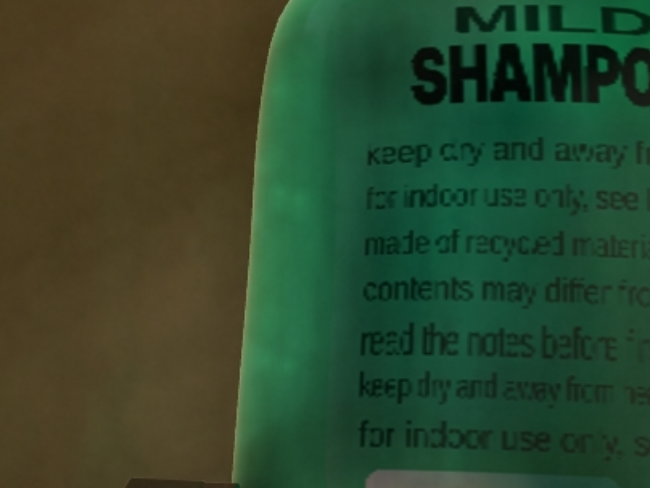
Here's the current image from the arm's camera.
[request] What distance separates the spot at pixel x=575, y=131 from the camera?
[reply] 9.3 cm.
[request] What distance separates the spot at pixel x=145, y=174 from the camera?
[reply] 16.7 cm.
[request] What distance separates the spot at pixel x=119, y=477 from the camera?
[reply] 15.6 cm.
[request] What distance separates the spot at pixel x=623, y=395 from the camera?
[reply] 8.9 cm.
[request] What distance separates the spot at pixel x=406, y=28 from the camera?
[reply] 9.7 cm.
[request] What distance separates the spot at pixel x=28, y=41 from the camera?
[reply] 17.9 cm.
